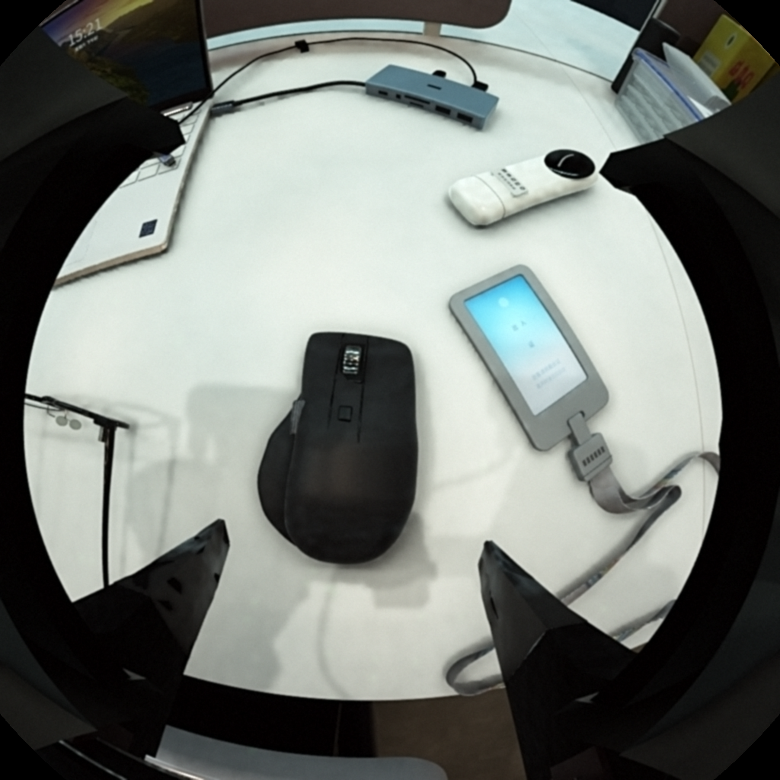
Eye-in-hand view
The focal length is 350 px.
(1) Give the two-axis move, ignoring depth, that centers the gripper on the blue-grey hub at 427,91. [cm] Use signs: + is left and down.
Solution: (-5.2, -27.0)
(2) Give the two-axis move, ignoring depth, that centers the gripper on the black eyeglasses at 109,430. [cm] Positive means left and down.
Solution: (+13.7, -1.6)
(3) Give the two-axis move, ignoring depth, that centers the gripper on the grey lanyard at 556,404. [cm] Use signs: + is left and down.
Solution: (-11.6, -0.9)
(4) Give the two-axis move, ignoring depth, that centers the gripper on the spot at 302,677. [cm] Count left and down as positive.
Solution: (+4.2, +13.7)
(5) Give the two-axis move, ignoring depth, that centers the gripper on the spot at 477,155. [cm] Use signs: + is left and down.
Solution: (-9.1, -19.1)
